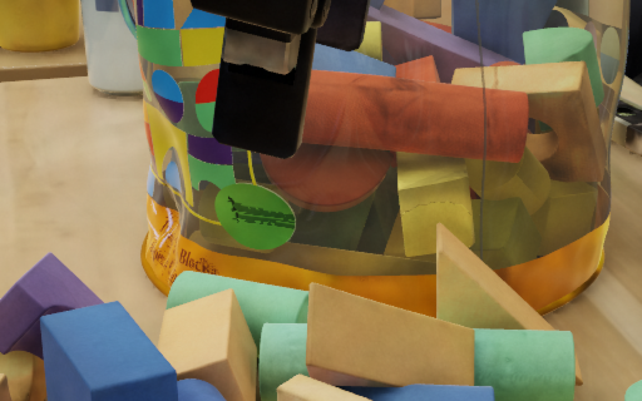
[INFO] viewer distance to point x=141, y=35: 789 mm
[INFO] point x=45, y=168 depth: 1023 mm
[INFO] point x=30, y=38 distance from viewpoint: 1298 mm
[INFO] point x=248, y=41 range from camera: 332 mm
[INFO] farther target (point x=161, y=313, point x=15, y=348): point x=161, y=313
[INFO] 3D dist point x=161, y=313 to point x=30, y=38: 566 mm
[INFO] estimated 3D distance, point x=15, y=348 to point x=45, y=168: 362 mm
